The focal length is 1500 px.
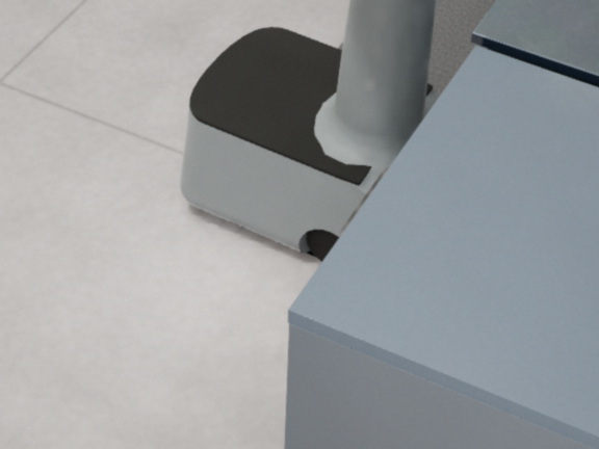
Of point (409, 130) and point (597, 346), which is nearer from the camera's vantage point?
point (597, 346)

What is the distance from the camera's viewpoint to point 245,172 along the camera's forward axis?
302.5 centimetres

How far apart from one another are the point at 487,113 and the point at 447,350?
1.490 ft

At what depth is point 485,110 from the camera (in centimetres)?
215.8

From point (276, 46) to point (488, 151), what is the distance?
1.158 meters

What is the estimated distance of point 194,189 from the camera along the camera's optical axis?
3128mm

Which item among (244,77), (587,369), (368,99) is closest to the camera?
(587,369)

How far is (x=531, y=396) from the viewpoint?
5.873 feet

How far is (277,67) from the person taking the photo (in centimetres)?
312.9

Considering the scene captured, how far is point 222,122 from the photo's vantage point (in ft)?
9.841

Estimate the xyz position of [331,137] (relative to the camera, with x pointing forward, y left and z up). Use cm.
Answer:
(297.1, -6.3, 17.2)

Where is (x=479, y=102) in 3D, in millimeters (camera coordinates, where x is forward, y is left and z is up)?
(2170, -261, 177)

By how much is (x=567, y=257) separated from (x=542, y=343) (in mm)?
157

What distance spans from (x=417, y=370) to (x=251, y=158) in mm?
1229

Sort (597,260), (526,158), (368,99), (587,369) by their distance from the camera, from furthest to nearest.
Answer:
(368,99) → (526,158) → (597,260) → (587,369)

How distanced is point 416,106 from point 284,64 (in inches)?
14.15

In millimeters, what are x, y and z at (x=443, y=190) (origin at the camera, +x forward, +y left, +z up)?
(2037, -196, 46)

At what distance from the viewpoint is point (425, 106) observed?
307.4 cm

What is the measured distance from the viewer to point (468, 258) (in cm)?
194.9

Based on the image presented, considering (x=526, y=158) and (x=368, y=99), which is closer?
(x=526, y=158)

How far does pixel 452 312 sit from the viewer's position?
188.1 cm

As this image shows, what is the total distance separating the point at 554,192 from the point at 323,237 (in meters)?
1.056

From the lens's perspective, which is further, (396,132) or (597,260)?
(396,132)
